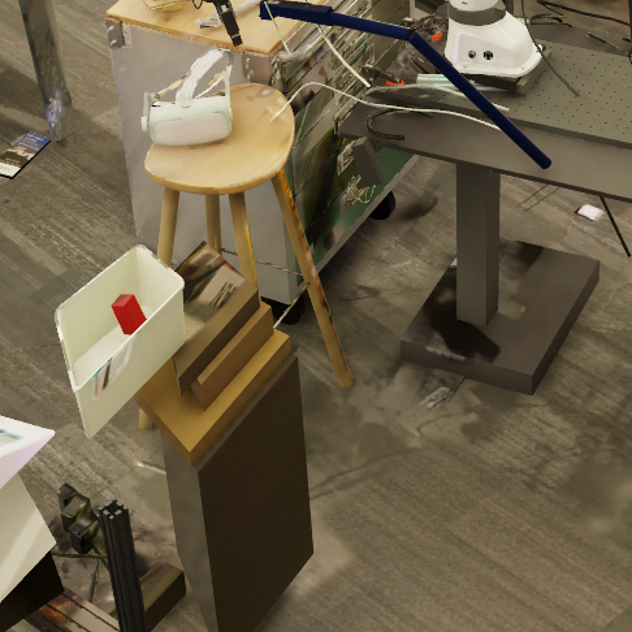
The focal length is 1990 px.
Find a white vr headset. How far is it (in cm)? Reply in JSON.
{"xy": [174, 129], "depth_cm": 445.9}
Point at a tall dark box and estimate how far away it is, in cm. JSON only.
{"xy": [256, 537], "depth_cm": 421.3}
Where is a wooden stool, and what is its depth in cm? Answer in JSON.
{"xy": [263, 154], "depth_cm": 444.6}
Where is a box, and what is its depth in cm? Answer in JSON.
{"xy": [195, 440], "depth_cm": 389.9}
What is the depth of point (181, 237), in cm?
510.5
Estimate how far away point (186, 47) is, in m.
4.686
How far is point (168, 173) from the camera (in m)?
4.385
